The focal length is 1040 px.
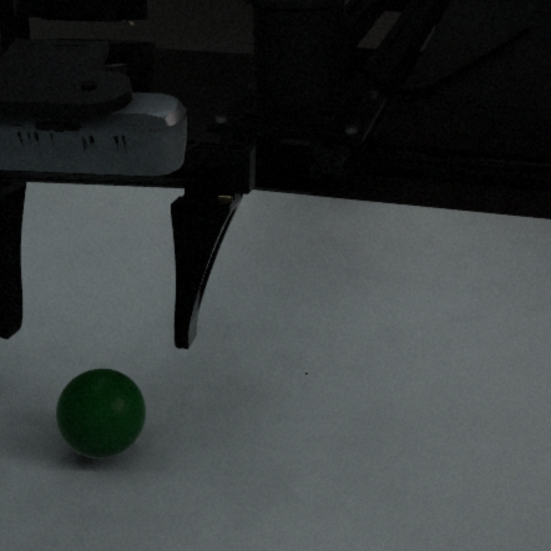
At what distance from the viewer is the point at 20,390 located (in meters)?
0.55

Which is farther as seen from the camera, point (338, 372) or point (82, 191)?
point (82, 191)

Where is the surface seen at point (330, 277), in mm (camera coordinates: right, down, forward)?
(36, 1, 679)

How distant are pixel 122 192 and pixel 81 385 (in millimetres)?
348

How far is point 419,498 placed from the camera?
0.48 metres

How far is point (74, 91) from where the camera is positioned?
375 millimetres

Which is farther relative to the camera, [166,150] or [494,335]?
[494,335]

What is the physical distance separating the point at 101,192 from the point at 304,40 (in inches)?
7.66

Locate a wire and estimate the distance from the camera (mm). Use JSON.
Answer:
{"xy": [436, 84], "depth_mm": 1012}

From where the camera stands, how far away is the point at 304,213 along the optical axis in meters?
0.77

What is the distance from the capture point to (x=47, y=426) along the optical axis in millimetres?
524

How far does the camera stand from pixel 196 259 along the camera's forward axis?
45.4cm

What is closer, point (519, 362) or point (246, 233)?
point (519, 362)

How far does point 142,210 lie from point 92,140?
40.1cm

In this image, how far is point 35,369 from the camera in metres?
0.57

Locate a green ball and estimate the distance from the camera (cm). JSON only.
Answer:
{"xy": [86, 407], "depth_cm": 47.7}

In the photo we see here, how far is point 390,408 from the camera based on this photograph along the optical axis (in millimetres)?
542

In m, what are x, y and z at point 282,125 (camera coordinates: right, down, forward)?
(0.005, -0.117, 0.814)

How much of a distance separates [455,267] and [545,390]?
0.15 meters
